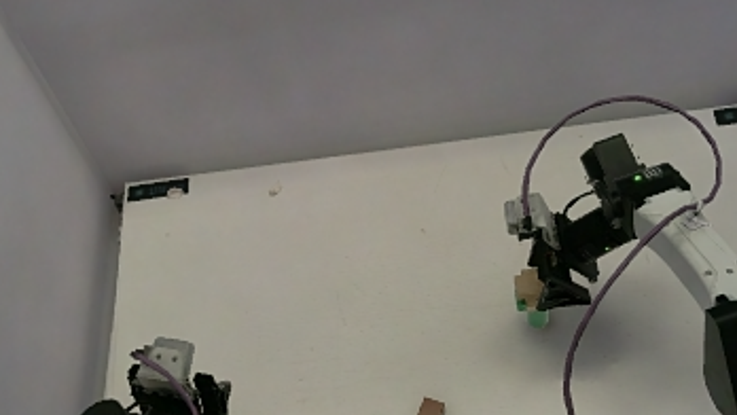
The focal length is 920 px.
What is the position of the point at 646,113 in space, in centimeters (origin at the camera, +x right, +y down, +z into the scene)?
(46.1, -15.5, 159.3)

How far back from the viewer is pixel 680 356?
132.2cm

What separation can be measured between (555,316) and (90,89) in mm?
800

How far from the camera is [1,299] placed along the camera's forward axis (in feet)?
3.870

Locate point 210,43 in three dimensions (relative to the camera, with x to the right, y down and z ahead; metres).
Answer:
(-0.237, -0.246, 1.391)

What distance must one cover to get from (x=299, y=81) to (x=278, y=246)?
0.270 m

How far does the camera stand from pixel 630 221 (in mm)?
1079

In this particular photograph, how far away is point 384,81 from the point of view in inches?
58.45

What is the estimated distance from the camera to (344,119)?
1.551 metres

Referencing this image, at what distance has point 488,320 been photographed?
139.1 cm

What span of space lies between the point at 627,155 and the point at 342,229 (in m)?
0.520

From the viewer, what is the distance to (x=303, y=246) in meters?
1.510

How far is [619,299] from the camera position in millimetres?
1385

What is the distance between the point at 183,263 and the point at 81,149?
26.0 cm

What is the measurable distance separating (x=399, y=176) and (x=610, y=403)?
51.0cm

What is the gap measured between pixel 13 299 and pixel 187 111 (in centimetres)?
44.5

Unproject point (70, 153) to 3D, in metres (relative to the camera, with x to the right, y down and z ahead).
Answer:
(-0.487, -0.089, 1.488)

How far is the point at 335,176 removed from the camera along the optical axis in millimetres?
1585
